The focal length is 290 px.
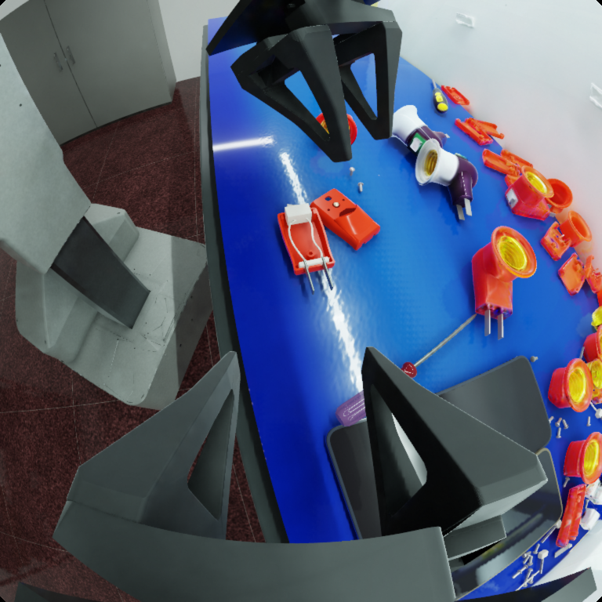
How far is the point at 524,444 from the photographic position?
145 mm

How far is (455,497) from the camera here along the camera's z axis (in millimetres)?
41

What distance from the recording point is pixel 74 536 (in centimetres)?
2.8

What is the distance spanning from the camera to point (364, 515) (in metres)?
0.13

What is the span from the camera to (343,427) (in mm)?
158

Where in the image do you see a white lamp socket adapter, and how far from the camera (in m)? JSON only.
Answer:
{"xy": [450, 168], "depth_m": 0.218}

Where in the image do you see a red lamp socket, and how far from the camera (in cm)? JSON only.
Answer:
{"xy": [497, 266], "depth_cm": 17.3}

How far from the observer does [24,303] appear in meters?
0.55

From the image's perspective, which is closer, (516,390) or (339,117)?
(339,117)

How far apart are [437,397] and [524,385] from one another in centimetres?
16.4

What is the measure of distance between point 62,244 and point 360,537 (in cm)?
57.9

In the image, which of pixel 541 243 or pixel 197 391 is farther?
pixel 541 243

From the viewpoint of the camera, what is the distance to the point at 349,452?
0.15m

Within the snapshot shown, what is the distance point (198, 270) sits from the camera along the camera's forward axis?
774 millimetres

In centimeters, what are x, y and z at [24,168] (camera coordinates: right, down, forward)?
(-40.9, -19.6, 25.8)

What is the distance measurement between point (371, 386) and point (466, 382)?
0.11 meters

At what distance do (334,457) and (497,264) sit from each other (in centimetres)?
16.8

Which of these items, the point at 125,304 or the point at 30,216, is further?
the point at 125,304

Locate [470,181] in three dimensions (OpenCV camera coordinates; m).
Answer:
(0.156, -0.110, 0.219)

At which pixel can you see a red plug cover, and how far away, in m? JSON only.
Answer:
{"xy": [357, 228], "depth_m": 0.209}
